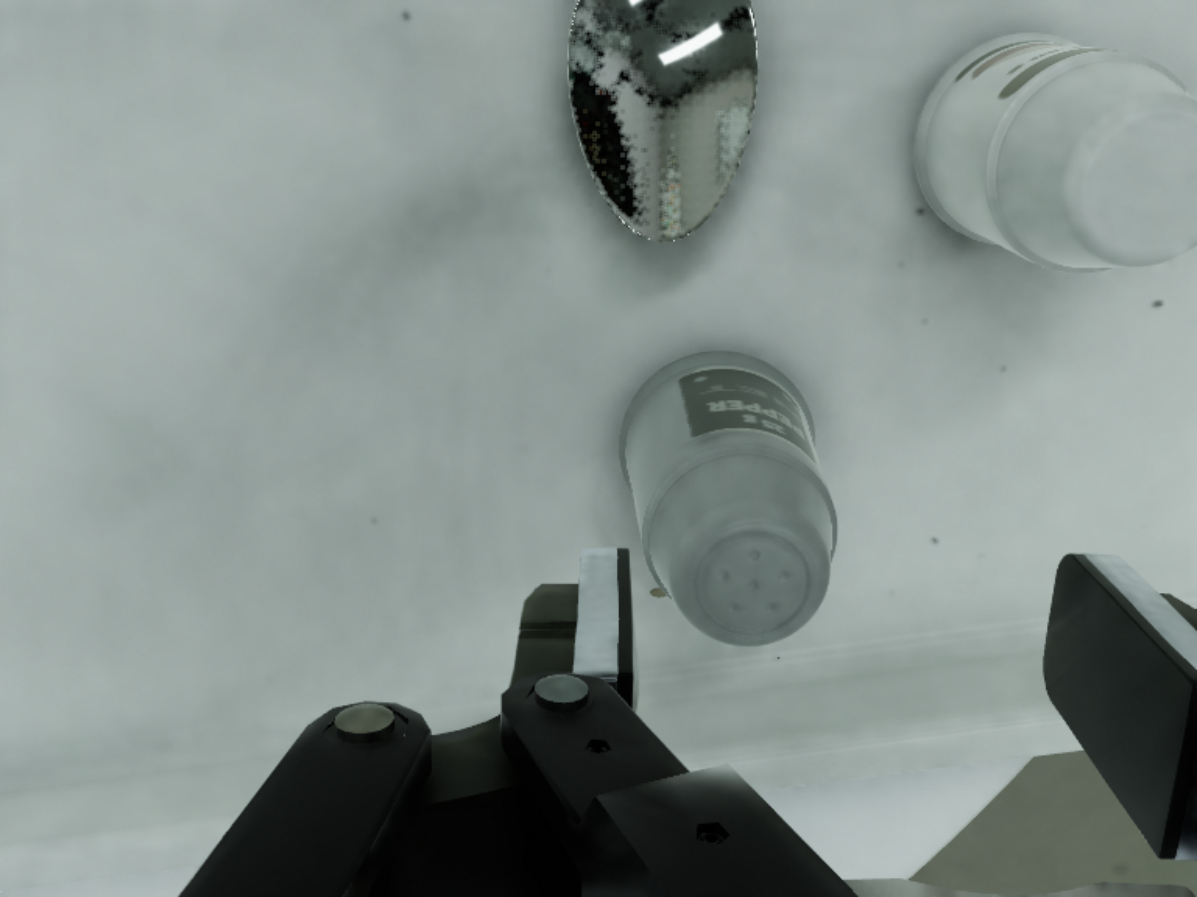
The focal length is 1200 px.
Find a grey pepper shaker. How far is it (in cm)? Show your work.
Location: (753, 495)
Edge pixels: (637, 522), (824, 475)
Size in pixels = sqrt((824 - 637)^2 + (522 - 475)^2) = 193 px
Real size ≈ 3.6 cm
Distance from the camera = focal length * real size / size in pixels = 1200 * 3.6 / 193 = 22.4 cm
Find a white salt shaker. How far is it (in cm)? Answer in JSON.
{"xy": [1034, 144], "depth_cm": 20.1}
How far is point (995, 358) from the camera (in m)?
0.271
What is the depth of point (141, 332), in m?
0.270
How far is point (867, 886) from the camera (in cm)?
9.4
